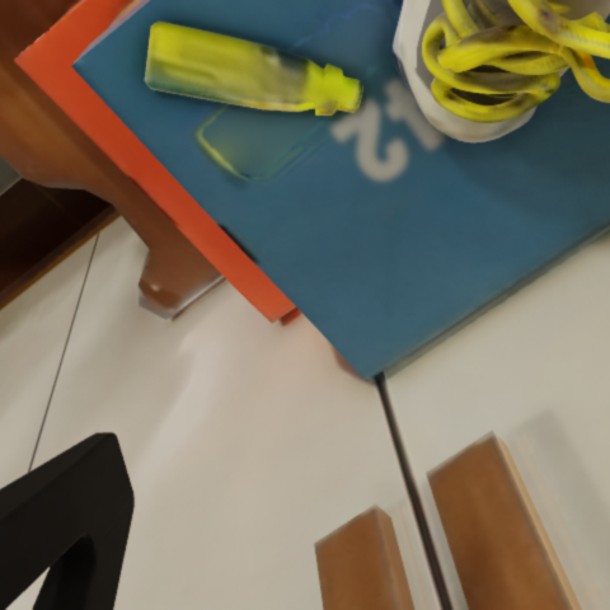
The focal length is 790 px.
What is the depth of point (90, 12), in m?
0.424
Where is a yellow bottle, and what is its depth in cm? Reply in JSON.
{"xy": [233, 60], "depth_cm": 32.5}
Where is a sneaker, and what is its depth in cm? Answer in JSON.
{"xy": [517, 59], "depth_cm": 27.3}
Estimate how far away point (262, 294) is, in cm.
53.3
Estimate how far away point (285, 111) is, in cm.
34.6
